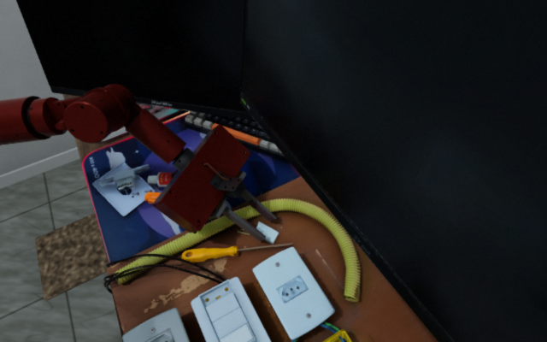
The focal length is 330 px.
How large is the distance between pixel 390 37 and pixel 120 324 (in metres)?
0.54

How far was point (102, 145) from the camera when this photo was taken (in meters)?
0.76

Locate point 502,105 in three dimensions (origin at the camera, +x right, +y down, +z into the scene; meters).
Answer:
(0.145, -0.041, 0.210)

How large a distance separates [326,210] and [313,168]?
0.736ft

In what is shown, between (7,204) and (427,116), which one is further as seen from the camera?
(7,204)

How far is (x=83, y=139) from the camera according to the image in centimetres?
41.4

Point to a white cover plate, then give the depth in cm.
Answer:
(133,203), 66.2 cm

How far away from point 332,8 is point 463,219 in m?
0.21

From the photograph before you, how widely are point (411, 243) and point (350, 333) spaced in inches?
10.08

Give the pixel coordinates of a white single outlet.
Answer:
(290,288)

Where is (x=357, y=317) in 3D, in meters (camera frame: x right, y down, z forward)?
(0.132, 0.230, 0.522)

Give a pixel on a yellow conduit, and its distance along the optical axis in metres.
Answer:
(349, 256), 0.557 metres

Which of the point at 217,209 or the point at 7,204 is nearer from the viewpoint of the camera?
the point at 217,209

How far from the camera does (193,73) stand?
25.61 inches

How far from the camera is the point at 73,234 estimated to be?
143.9 cm

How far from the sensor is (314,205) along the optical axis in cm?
61.7

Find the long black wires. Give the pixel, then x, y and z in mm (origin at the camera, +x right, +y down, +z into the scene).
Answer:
(173,267), at (-152, 146, 504)

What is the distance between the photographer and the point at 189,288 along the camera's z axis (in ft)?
1.80

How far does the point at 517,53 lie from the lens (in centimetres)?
19.4

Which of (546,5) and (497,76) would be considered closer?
(546,5)

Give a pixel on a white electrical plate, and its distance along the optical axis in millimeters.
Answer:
[222,321], 462 millimeters

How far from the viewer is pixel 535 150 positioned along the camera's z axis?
0.20 metres
